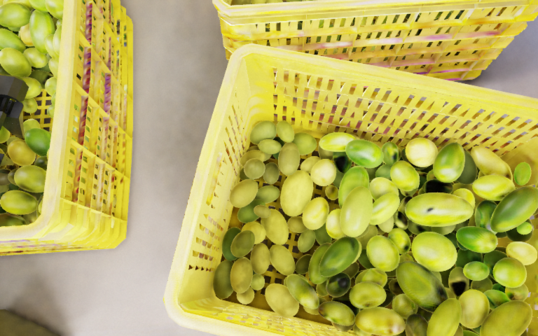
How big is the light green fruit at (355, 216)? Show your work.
Physical size ≈ 7.9 cm
Edges: (350, 236), (363, 186)
Size in the image = sqrt((363 - 350)^2 + (236 - 186)^2) = 52 px
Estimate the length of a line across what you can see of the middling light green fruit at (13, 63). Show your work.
Physical size ≈ 4.0 cm
Edges: (6, 71), (23, 54)
Size in the image = sqrt((23 - 6)^2 + (71 - 54)^2) = 24 px
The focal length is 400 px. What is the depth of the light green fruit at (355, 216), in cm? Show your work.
Depth = focal length * physical size / size in the image = 400 * 7.9 / 52 = 60.8 cm
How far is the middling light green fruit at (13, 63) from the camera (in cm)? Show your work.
Depth = focal length * physical size / size in the image = 400 * 4.0 / 24 = 66.7 cm
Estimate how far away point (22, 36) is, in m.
0.727
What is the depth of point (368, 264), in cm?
64.2
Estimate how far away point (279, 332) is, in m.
0.437
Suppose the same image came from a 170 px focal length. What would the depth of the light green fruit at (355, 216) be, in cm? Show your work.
Depth = focal length * physical size / size in the image = 170 * 7.9 / 52 = 25.8 cm
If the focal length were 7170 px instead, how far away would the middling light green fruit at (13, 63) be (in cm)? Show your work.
Depth = focal length * physical size / size in the image = 7170 * 4.0 / 24 = 1195.0 cm
